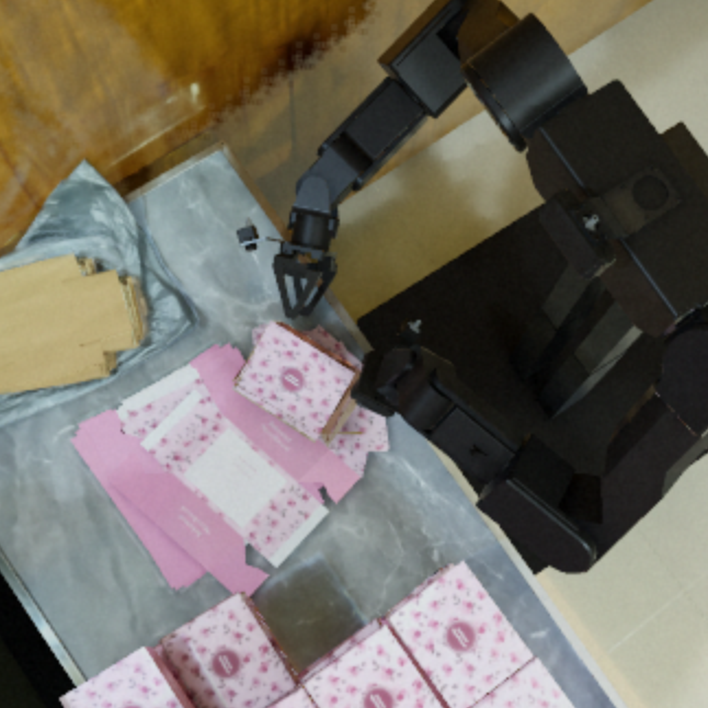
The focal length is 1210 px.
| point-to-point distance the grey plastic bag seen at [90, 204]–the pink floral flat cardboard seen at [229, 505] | 1.6 feet |
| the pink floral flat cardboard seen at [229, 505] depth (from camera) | 5.9 feet |
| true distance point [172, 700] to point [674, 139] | 3.0 feet |
